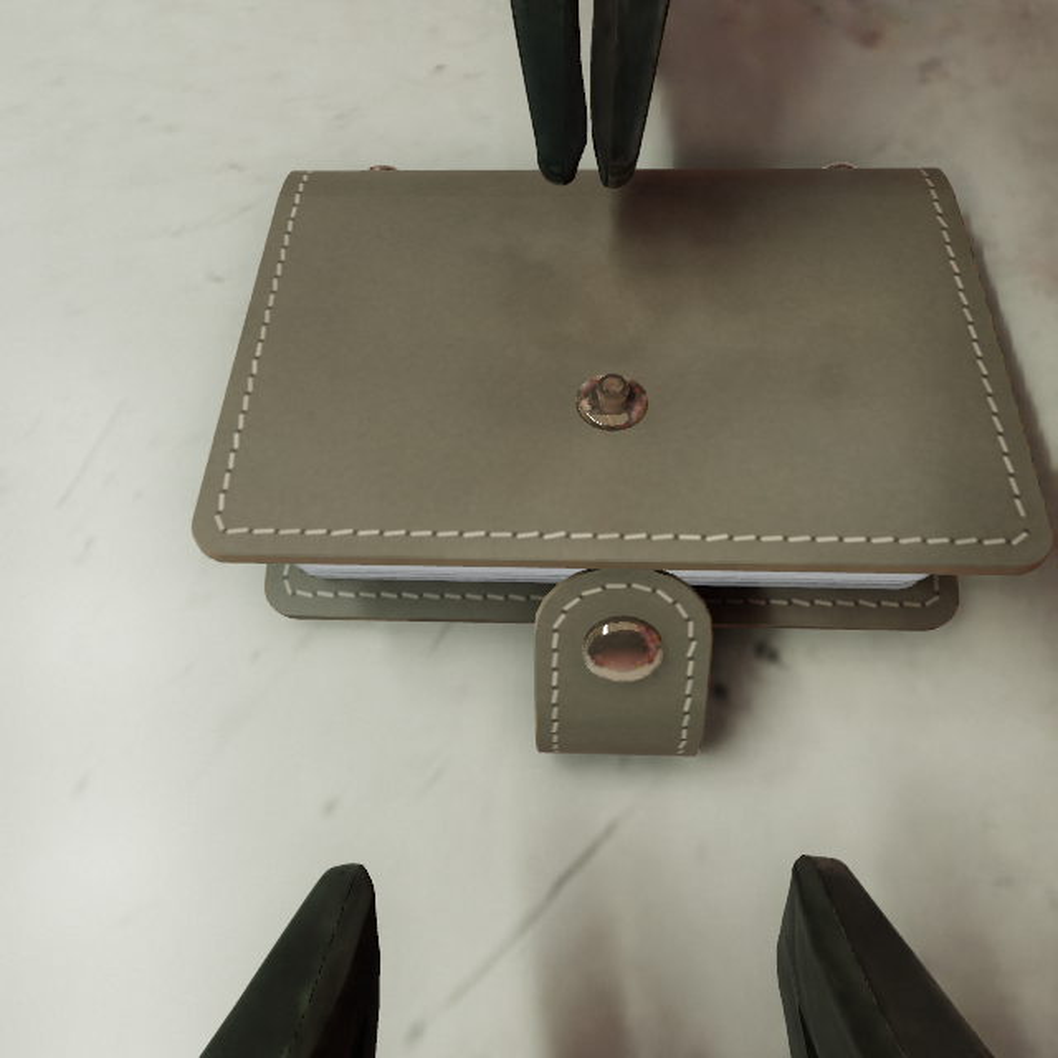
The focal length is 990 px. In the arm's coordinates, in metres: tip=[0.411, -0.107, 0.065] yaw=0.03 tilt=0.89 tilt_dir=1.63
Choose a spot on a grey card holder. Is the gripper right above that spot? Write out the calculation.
Grey card holder: pixel (667, 334)
Where the gripper would land: (572, 876)
Error right in the picture ≈ 0.013 m
Error up in the picture ≈ 0.072 m
Picture right, in the arm's axes = (cos(yaw), sin(yaw)) = (cos(0.03), sin(0.03)) = (1.000, 0.030)
Picture up, in the arm's axes = (-sin(yaw), cos(yaw)) = (-0.030, 1.000)
Move = error right × picture right + error up × picture up = 0.013 × (1.000, 0.030) + 0.072 × (-0.030, 1.000) = (0.011, 0.072) m
New position = tip + move = (0.411, -0.107) + (0.011, 0.072) = (0.422, -0.035) m
Distance to move = √(0.011² + 0.072²) = 0.073 m
Lined up (within 0.02 m)? 0.073 ≥ 0.02, so no
